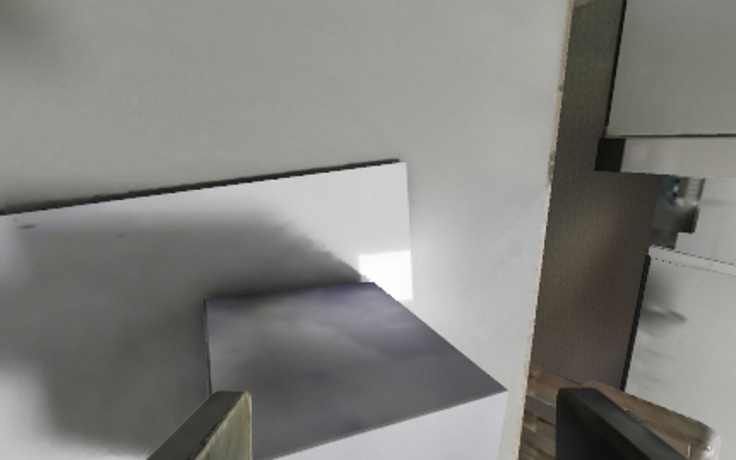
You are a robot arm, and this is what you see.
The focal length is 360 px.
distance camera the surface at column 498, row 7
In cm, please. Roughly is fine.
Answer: 26 centimetres
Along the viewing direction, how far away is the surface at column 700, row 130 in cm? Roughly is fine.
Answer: 117 centimetres
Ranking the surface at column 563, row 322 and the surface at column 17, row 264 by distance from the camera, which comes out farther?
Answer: the surface at column 563, row 322
